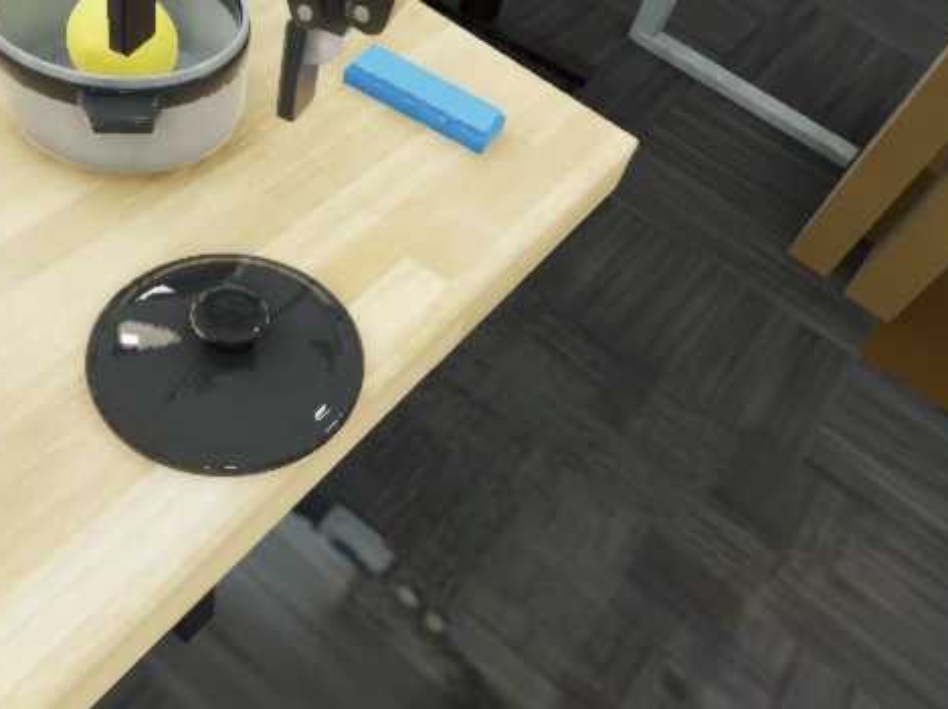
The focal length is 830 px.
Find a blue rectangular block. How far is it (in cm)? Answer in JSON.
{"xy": [378, 83], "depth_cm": 48.8}
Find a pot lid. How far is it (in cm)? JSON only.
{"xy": [197, 344], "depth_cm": 34.7}
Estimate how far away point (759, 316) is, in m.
1.573
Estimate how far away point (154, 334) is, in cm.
35.0
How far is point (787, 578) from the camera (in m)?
1.254
